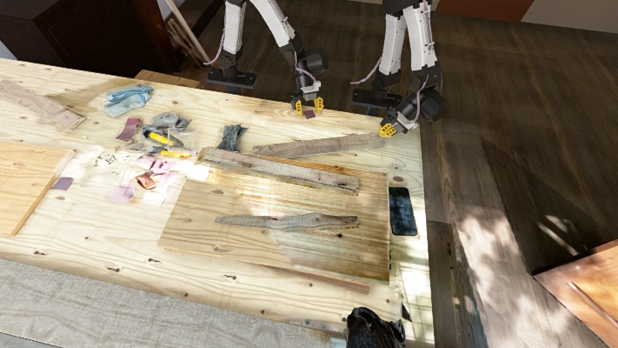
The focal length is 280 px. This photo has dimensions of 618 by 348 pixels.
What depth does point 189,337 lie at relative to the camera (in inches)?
25.06

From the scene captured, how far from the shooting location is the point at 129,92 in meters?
1.071

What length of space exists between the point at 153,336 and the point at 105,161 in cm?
60.1

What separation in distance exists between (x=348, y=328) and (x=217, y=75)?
3.458 feet

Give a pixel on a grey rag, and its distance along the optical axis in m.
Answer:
[169,119], 1.017 m

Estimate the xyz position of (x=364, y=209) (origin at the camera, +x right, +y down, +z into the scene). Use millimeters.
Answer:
(157, 100, 807)

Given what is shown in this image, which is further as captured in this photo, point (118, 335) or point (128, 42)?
point (128, 42)

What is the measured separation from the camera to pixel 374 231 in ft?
2.531

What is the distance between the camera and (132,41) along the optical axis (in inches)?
77.52

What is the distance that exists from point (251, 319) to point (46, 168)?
2.703 feet

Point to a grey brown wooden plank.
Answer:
(355, 142)

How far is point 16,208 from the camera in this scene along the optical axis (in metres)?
0.806

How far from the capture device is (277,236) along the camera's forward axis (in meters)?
0.750

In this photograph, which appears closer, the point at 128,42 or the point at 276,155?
the point at 276,155

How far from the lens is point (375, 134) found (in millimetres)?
1050

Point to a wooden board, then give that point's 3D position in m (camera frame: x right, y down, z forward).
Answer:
[353,247], at (0.115, 0.192, 0.744)

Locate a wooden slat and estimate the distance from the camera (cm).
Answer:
(242, 161), 86.0 cm

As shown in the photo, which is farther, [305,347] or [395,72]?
[395,72]

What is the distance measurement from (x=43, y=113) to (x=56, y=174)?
32.5 centimetres

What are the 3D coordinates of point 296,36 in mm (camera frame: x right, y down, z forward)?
(-43, -479, 973)

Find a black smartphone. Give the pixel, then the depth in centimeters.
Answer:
(402, 227), 84.7 centimeters

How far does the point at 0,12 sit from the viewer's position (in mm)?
1315

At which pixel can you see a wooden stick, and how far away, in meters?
(335, 220), 0.773 meters
